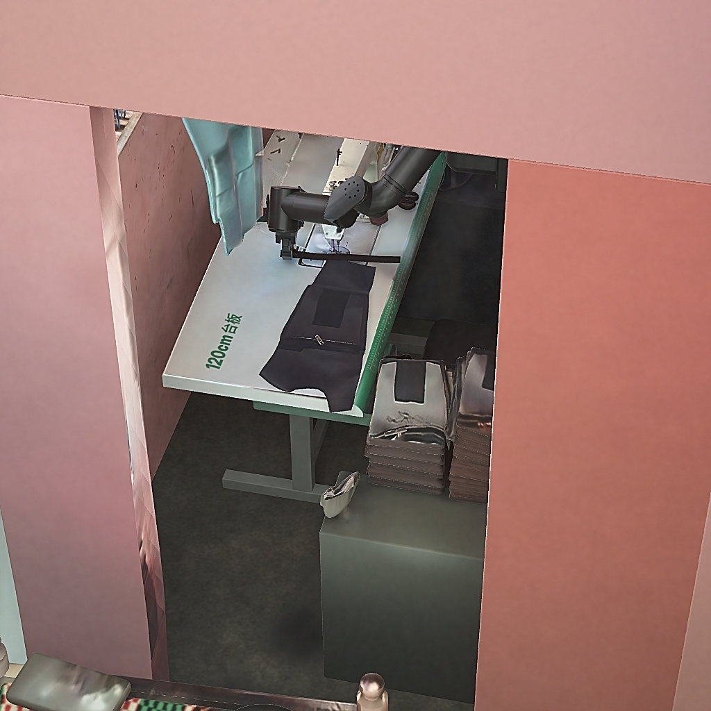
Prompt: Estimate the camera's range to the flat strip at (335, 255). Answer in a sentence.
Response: From where the picture was taken, the flat strip at (335, 255) is about 4.91 m away.

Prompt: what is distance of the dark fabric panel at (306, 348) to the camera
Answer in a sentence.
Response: Along the camera's viewing axis, the dark fabric panel at (306, 348) is 4.64 m out.

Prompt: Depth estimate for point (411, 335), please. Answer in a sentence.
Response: The estimated depth of point (411, 335) from the camera is 5.75 m.

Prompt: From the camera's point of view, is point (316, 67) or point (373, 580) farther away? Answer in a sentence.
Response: Between point (373, 580) and point (316, 67), the more distant from the lens is point (373, 580).

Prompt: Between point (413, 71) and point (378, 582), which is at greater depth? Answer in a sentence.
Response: For point (413, 71) versus point (378, 582), the deeper object is point (378, 582).

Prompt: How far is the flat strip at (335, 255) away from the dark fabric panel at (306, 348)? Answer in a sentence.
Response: The actual distance between the flat strip at (335, 255) and the dark fabric panel at (306, 348) is close to 0.38 m.

